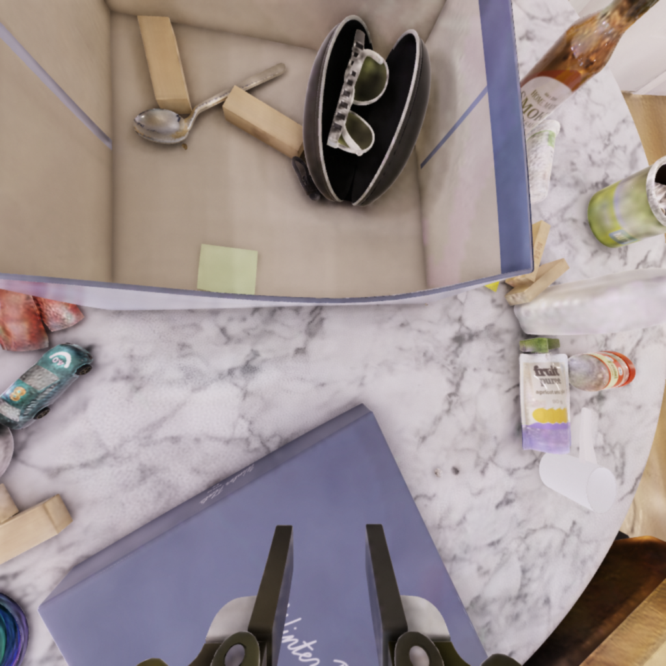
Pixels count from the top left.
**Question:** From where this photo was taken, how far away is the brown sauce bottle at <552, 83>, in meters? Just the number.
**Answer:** 0.242

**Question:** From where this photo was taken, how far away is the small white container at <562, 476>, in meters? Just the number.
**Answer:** 0.274

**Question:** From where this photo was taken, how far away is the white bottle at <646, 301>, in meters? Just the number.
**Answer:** 0.200

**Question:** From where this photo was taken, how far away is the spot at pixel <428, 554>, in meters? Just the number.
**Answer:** 0.237

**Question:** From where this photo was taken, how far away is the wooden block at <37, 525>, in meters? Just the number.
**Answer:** 0.184

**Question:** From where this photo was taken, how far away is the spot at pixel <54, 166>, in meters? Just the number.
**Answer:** 0.164

